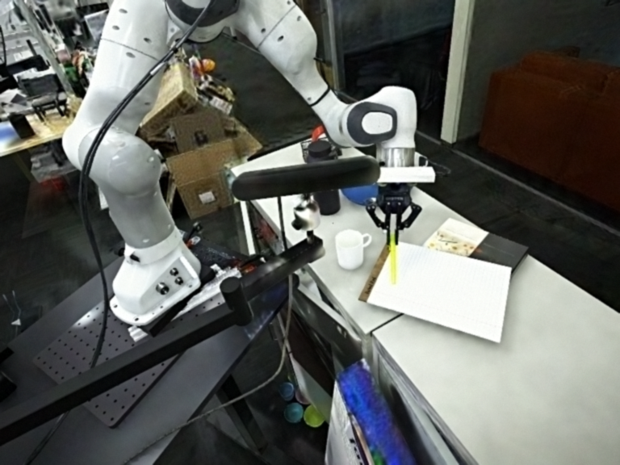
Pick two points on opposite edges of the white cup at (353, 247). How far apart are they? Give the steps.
Actual span: about 10.1 cm
Endpoints: (353, 230), (353, 268)
Apparent span = 268 - 230 = 38 px
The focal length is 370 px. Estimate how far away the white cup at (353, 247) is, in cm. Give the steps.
Distance = focal length * actual span / apparent span = 370 * 10.1 / 38 = 98.3 cm
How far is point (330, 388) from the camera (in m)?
1.311
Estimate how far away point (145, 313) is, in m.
0.829
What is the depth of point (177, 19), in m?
0.651
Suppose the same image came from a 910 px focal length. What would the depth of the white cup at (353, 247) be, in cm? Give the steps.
Distance = focal length * actual span / apparent span = 910 * 10.1 / 38 = 241.9 cm
